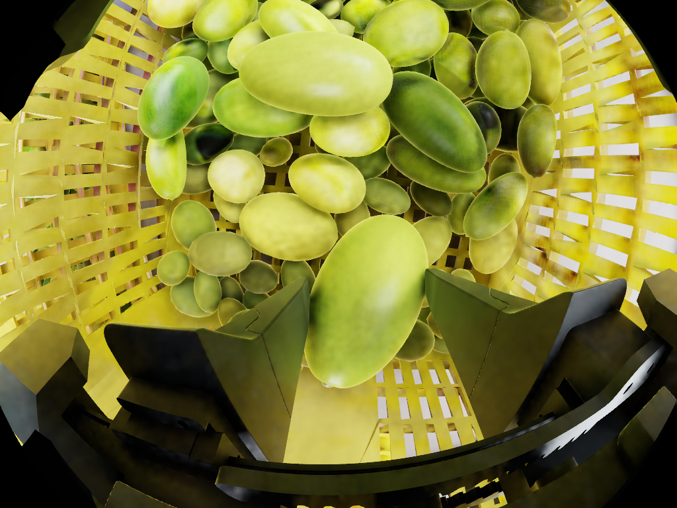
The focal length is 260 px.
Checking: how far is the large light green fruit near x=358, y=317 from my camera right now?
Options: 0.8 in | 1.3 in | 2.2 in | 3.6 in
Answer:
3.6 in
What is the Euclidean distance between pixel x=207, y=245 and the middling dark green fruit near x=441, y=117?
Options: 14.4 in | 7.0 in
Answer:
7.0 in
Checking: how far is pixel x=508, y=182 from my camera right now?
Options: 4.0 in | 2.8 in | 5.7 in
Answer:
5.7 in
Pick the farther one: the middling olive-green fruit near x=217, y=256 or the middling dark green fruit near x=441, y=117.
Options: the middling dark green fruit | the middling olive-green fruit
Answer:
the middling olive-green fruit
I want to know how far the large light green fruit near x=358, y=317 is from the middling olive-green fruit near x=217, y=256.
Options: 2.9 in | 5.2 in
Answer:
5.2 in
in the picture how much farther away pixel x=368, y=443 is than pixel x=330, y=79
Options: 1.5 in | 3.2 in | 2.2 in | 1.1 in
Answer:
1.5 in
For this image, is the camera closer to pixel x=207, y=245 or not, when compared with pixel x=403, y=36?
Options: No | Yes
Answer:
No
